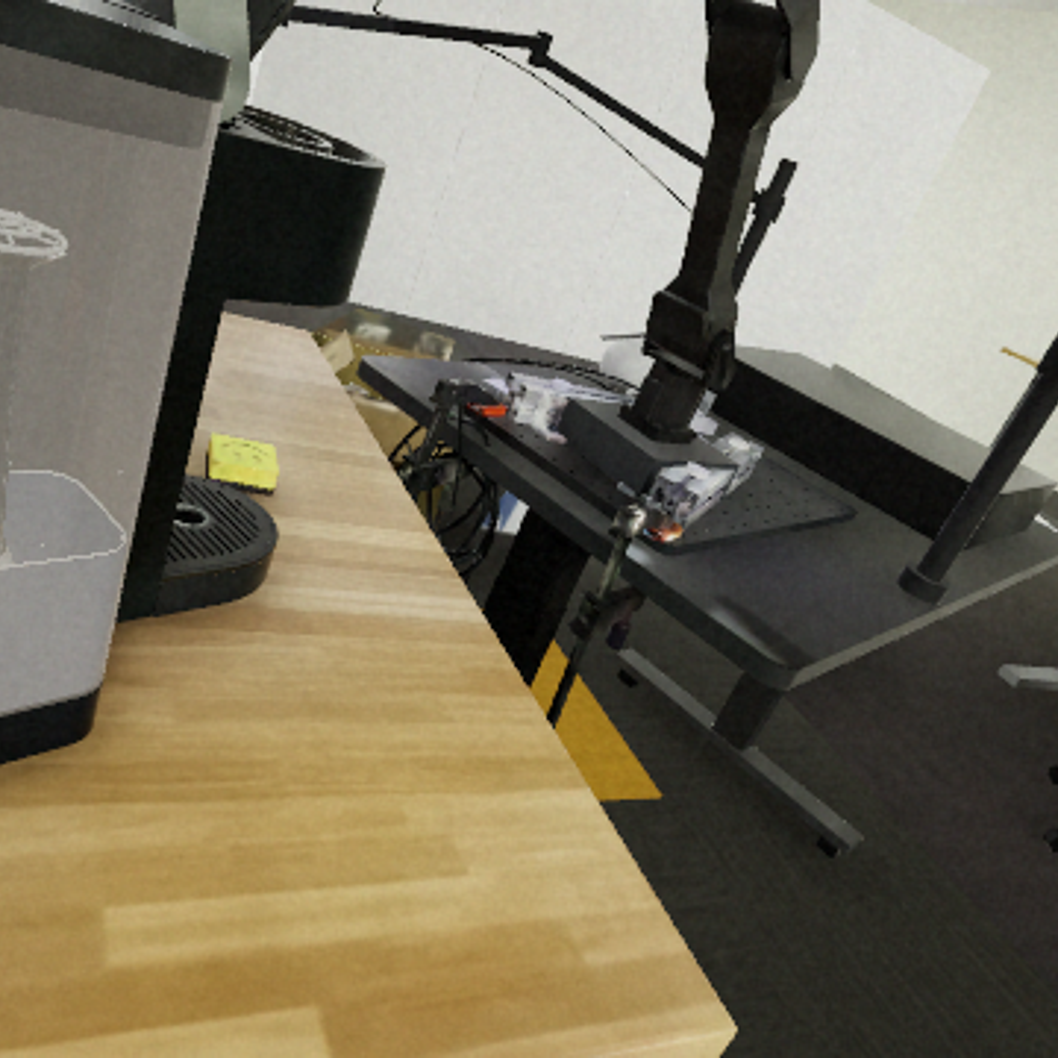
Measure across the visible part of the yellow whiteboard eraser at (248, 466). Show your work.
Real size ≈ 5.5 cm
Edge pixels: (205, 457), (278, 472)
Apparent size = √((278 - 205)² + (472 - 457)²) = 75 px
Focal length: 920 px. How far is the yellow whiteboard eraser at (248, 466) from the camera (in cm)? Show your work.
Distance = focal length · real size / apparent size = 920 · 5.5 / 75 = 67.5 cm
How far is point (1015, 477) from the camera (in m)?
1.328
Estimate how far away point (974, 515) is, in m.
0.934
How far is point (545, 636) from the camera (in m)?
1.029
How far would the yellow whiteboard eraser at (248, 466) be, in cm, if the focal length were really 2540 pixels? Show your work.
Distance = focal length · real size / apparent size = 2540 · 5.5 / 75 = 186.3 cm
